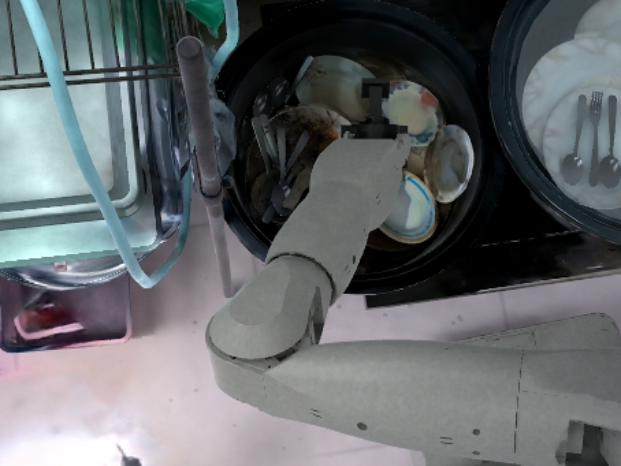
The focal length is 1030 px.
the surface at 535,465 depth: 1.00 m
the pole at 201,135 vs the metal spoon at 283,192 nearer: The pole
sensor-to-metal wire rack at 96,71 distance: 0.98 m
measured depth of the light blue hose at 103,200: 1.12 m
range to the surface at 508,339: 2.31 m
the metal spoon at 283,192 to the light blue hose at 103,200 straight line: 0.71 m
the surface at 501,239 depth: 1.88 m
